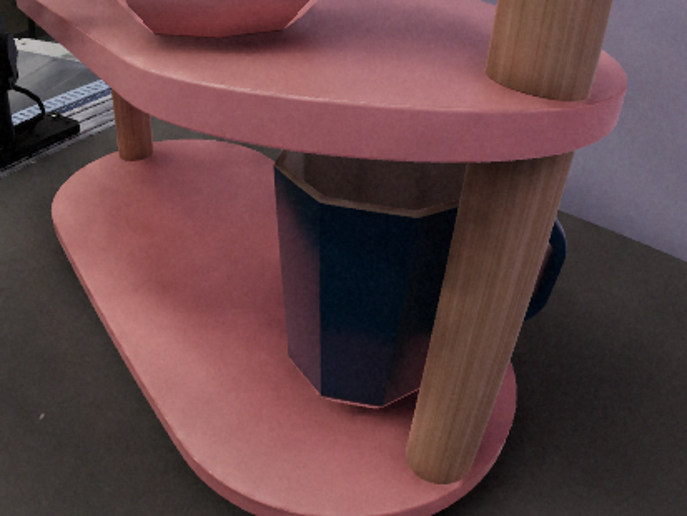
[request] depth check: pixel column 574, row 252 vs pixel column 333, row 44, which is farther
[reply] pixel column 574, row 252
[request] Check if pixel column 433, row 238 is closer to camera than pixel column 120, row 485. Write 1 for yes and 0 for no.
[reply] 1
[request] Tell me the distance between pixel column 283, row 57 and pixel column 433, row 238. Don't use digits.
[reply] eighty-five millimetres
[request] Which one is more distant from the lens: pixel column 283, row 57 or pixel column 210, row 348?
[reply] pixel column 210, row 348
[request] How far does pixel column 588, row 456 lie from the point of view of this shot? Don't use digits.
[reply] two hundred eighty-six millimetres
